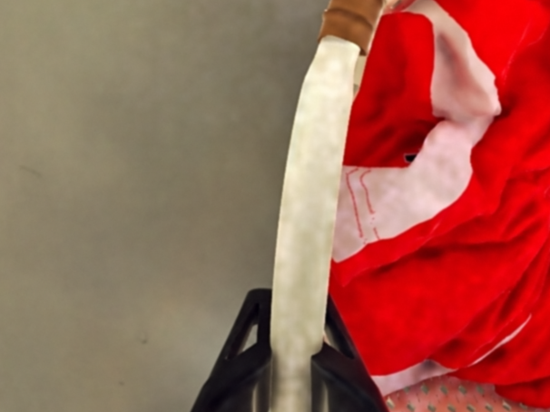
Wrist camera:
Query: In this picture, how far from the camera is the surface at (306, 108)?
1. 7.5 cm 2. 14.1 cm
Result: 1
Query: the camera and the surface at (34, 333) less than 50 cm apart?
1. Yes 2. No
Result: 1
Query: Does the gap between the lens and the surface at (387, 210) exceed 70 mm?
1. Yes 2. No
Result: 1
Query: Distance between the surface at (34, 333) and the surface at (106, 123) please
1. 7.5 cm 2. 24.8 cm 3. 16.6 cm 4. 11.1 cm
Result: 3
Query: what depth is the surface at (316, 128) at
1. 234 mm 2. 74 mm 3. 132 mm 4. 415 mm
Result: 2
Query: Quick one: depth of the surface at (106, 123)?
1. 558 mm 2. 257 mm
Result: 2
